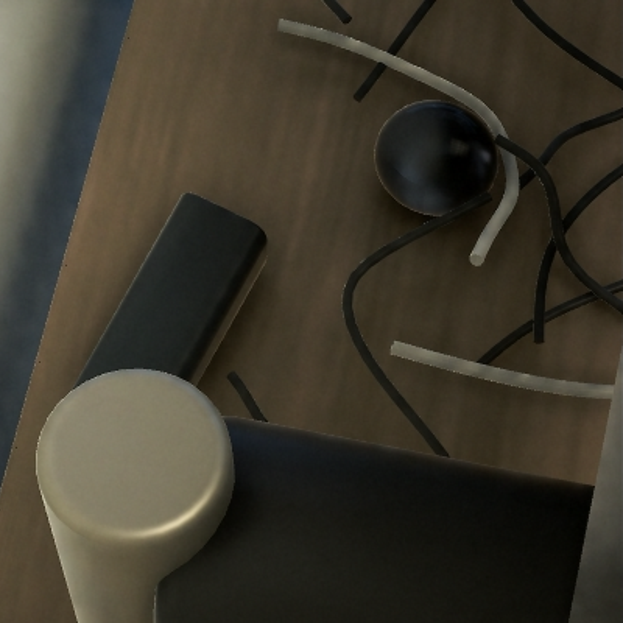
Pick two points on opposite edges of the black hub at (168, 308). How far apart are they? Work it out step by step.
Real size: about 4.2 cm
Endpoints: (129, 287), (222, 339)
Apparent size = sqrt((222 - 129)^2 + (339 - 287)^2) = 107 px
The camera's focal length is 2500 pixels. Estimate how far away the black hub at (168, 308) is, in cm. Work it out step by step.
Distance = focal length * real size / apparent size = 2500 * 4.2 / 107 = 98.1 cm
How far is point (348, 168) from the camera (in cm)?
102.8
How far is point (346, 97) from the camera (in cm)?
104.5
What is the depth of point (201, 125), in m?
1.044
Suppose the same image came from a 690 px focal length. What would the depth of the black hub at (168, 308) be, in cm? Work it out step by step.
Distance = focal length * real size / apparent size = 690 * 4.2 / 107 = 27.1 cm
